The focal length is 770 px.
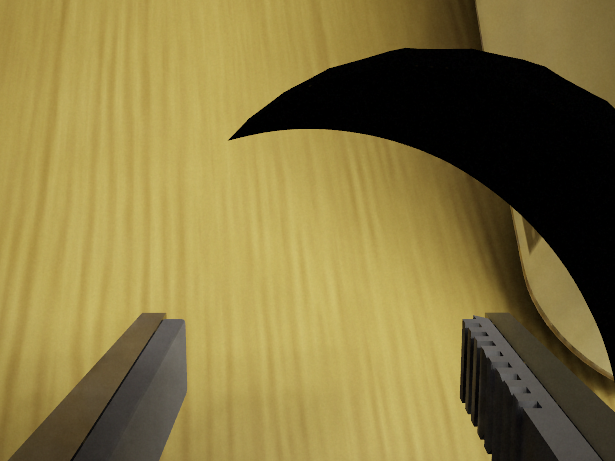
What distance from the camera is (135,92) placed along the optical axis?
0.24 metres

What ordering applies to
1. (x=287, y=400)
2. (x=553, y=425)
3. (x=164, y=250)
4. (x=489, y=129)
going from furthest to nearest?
(x=164, y=250)
(x=287, y=400)
(x=553, y=425)
(x=489, y=129)

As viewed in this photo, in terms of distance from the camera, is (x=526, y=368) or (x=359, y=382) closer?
(x=526, y=368)

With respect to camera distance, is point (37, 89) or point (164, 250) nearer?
point (164, 250)

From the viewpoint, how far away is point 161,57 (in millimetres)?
253

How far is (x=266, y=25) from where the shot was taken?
266 millimetres

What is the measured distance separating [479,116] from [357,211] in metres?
0.21

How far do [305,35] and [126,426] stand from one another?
0.684ft

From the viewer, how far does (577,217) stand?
17 mm

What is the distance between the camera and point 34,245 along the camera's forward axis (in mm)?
208

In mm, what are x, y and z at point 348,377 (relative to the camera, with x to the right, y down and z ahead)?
(10, 37, 196)

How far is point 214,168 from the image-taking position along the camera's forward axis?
0.23 meters

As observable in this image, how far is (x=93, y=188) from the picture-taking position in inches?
8.69

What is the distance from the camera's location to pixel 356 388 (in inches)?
7.66

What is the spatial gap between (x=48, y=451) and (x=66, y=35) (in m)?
0.21

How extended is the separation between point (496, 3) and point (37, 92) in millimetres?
145

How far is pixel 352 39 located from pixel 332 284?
0.324ft

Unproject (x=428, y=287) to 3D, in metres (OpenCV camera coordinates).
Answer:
(0.034, 0.016, 0.213)

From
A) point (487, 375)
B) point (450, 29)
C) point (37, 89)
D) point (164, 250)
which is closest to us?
point (487, 375)

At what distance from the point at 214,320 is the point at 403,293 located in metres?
0.05

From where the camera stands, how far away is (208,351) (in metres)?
0.20

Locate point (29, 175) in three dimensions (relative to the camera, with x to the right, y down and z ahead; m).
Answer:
(-0.080, -0.016, 0.221)

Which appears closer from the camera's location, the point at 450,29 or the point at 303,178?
the point at 303,178
